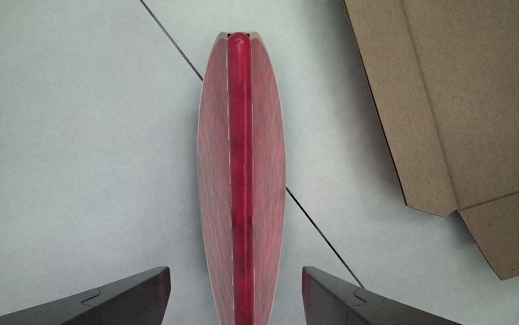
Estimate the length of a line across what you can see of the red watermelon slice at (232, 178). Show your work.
Real size ≈ 4.4 cm
Endpoints: (198, 178), (285, 178)
Size in pixels = 285 − 198 = 87 px
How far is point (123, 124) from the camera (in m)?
0.21
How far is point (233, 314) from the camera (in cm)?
16.6
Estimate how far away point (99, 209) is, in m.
0.22
